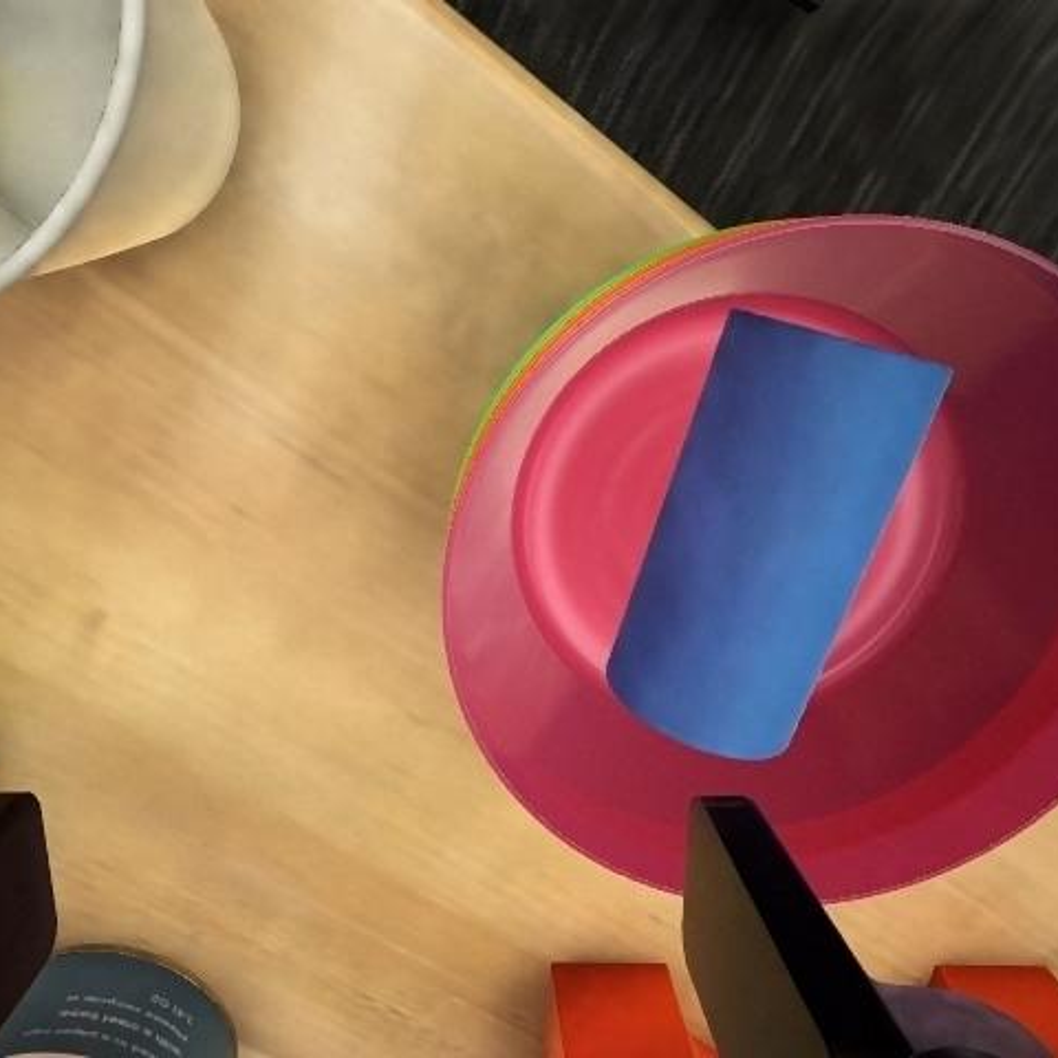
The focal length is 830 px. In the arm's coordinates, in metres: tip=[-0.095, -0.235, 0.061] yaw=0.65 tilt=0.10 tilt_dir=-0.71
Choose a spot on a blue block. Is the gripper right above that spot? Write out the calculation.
Blue block: pixel (750, 543)
Spot straight below the gripper: (411, 543)
Error right in the picture ≈ 0.061 m
Error up in the picture ≈ 0.022 m
Picture right, in the arm's axes = (cos(yaw), sin(yaw)) = (cos(0.65), sin(0.65)) = (0.796, 0.605)
Picture up, in the arm's axes = (-sin(yaw), cos(yaw)) = (-0.605, 0.796)
Move = error right * picture right + error up * picture up = 0.061 * (0.796, 0.605) + 0.022 * (-0.605, 0.796) = (0.035, 0.054) m
New position = tip + move = (-0.095, -0.235) + (0.035, 0.054) = (-0.060, -0.181) m
Length of the move = sqrt(0.035^2 + 0.054^2) = 0.064 m
Lined up (within 0.02 m)? 0.064 >= 0.02, so no
